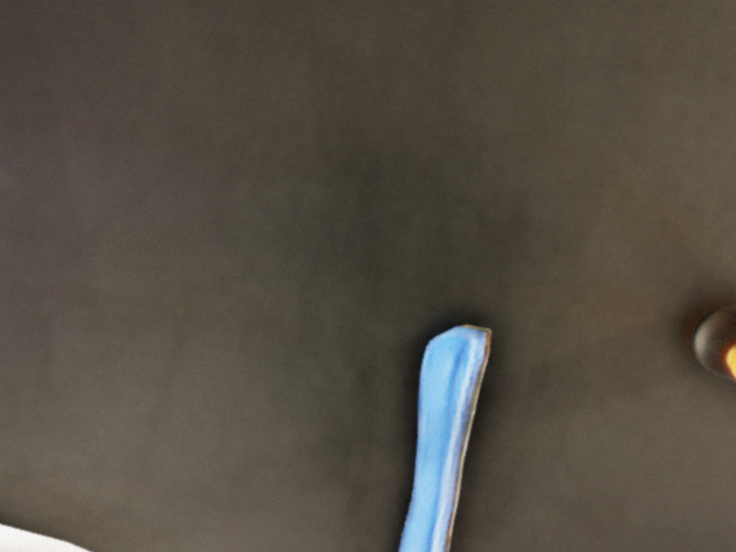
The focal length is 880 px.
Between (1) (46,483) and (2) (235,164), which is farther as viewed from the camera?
(1) (46,483)

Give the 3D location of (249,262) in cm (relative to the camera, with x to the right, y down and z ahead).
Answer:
(-2.9, -0.3, 21.6)

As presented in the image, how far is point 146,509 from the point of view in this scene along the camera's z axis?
0.766 feet

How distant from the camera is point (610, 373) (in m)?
0.220

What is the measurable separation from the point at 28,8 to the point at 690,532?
8.19 inches

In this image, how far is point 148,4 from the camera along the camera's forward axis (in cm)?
20.3

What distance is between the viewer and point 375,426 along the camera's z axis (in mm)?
226

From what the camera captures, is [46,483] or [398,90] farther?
[46,483]

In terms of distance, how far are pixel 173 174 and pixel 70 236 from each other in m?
0.031

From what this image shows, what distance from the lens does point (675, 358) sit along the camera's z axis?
0.717 feet

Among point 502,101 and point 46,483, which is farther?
point 46,483

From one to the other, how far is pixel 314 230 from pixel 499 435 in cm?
7.0

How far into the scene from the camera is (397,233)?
0.700 ft

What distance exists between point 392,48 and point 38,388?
0.124 m

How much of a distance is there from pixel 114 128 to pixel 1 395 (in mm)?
77

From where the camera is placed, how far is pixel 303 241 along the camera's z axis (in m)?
0.215

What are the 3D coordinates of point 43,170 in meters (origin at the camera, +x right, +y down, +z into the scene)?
(-0.079, -0.026, 0.213)

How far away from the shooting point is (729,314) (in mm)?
205

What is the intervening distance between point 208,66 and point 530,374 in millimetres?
108

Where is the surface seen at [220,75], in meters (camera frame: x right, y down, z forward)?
(-0.034, -0.047, 0.206)

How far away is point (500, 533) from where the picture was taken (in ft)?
0.759
